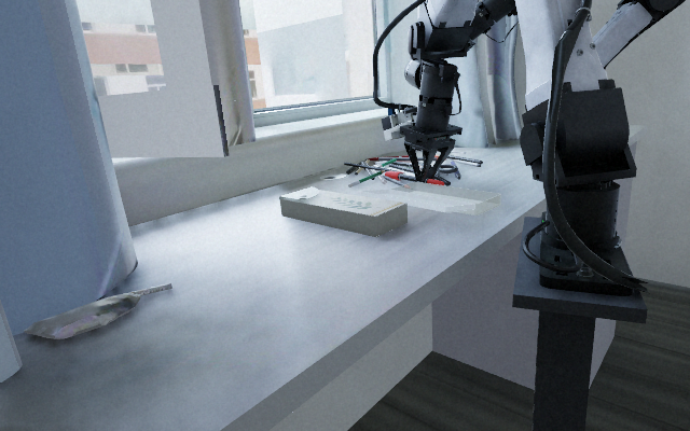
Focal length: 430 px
- Nearer to camera: pixel (555, 380), or pixel (339, 175)?
- pixel (555, 380)
- Of pixel (576, 154) and pixel (321, 108), which one is farther from the camera?
- pixel (321, 108)
- How much is the distance from pixel (321, 108) to pixel (339, 175)?
- approx. 340 mm
- Is it more than 600 mm from the camera to pixel (400, 136)? Yes or no?
- yes
- Now determine: pixel (294, 209) or pixel (140, 127), which is farther from the camera?
- pixel (294, 209)
